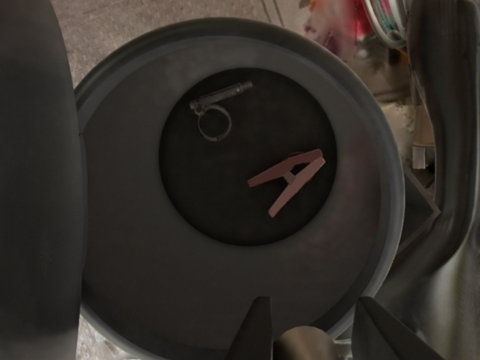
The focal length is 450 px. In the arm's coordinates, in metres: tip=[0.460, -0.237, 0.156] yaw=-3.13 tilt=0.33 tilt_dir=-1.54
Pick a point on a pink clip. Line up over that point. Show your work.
Pink clip: pixel (268, 175)
Where the gripper would land: (277, 177)
Offset right in the image ≈ -0.007 m
Offset up in the image ≈ 0.002 m
Image right, in the arm's axes = (cos(yaw), sin(yaw)) = (cos(-3.13), sin(-3.13)) = (-1.000, -0.012)
Image up, in the arm's axes = (-sin(yaw), cos(yaw)) = (0.012, -1.000)
Move = offset right × image right + offset up × image up = -0.007 × (-1.000, -0.012) + 0.002 × (0.012, -1.000) = (0.007, -0.002) m
Goal = tip + move = (0.460, -0.237) + (0.007, -0.002) = (0.467, -0.239) m
Length of the move = √(0.007² + (-0.002)²) = 0.007 m
Lined up before moving (within 0.02 m)? 0.007 < 0.02, so yes
